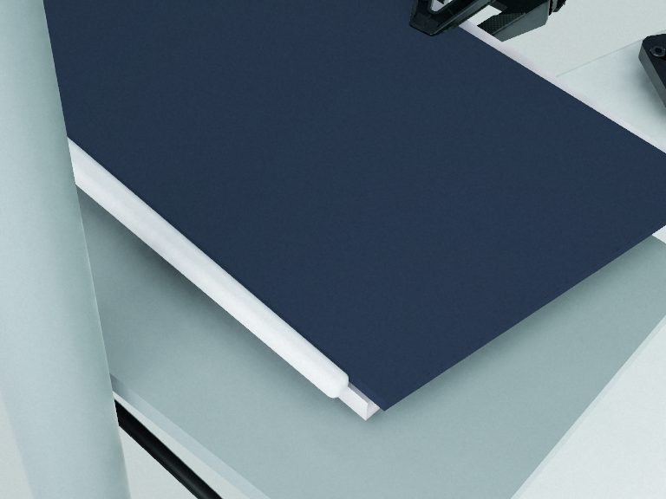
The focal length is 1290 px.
- depth of pixel [496, 139]: 588mm
- point-to-point distance pixel [96, 55]–pixel [29, 106]: 252mm
- shallower of pixel [467, 318] and pixel [96, 55]: pixel [467, 318]
- straight-line distance pixel [467, 318] to pixel [325, 13]: 195mm
- pixel [325, 13] depth value: 636mm
